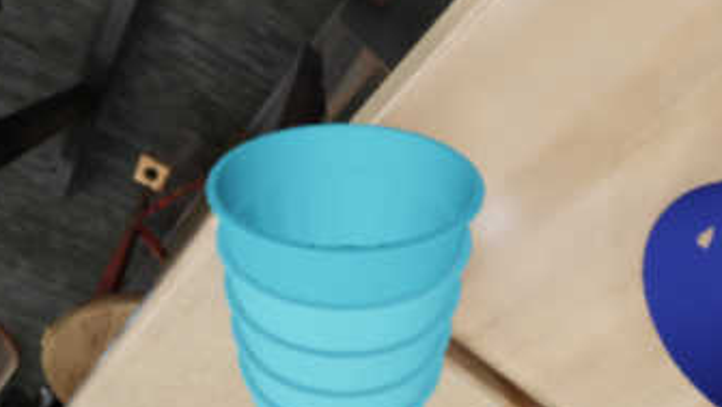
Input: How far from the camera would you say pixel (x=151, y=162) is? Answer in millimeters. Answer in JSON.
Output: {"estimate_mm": 1129}
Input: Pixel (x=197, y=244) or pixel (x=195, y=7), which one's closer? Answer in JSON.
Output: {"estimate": "pixel (x=197, y=244)"}
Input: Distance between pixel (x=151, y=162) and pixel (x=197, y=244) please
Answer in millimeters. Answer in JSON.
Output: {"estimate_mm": 1087}
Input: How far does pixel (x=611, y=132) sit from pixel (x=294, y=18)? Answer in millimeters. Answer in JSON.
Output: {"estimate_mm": 1020}
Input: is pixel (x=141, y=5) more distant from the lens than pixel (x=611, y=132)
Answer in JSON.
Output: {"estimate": true}
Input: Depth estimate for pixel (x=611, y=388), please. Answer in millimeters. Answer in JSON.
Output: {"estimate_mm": 228}
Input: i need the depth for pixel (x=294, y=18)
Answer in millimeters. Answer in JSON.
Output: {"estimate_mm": 1076}
